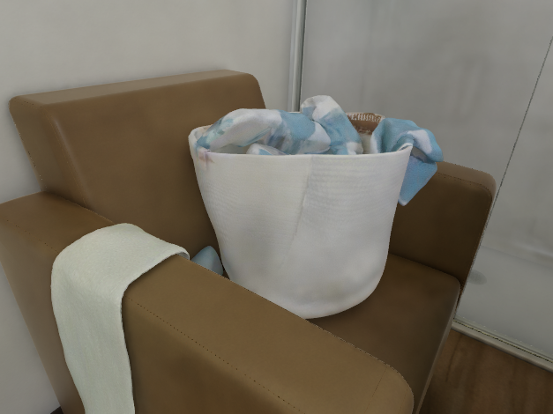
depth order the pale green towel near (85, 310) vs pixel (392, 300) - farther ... pixel (392, 300)
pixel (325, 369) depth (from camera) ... 35.6 cm
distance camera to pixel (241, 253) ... 68.3 cm
